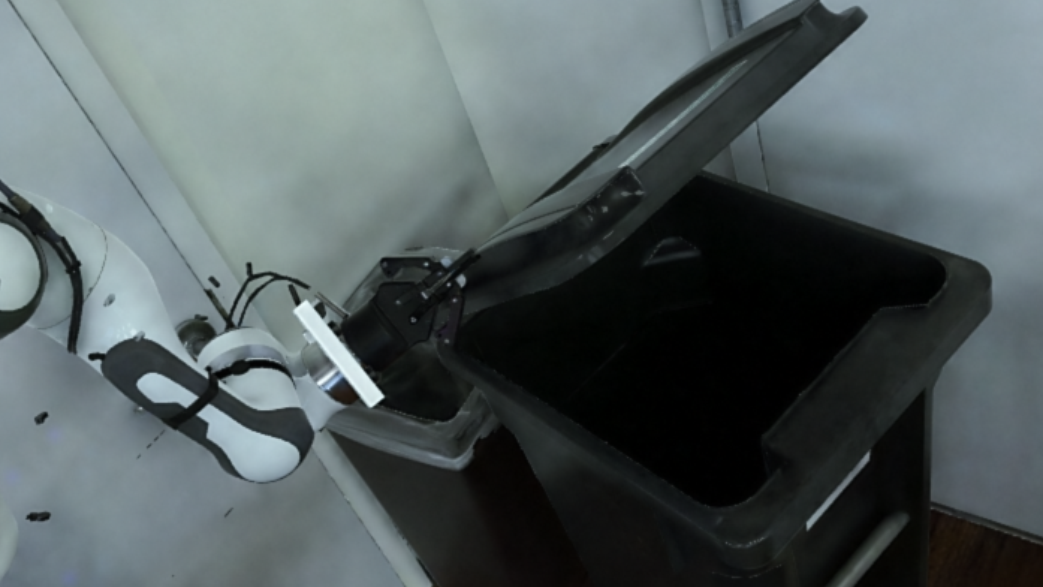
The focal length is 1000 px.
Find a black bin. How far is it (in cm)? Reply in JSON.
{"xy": [699, 400], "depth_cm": 177.6}
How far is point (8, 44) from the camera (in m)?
1.239
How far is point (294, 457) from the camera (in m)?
1.035
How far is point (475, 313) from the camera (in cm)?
140.0
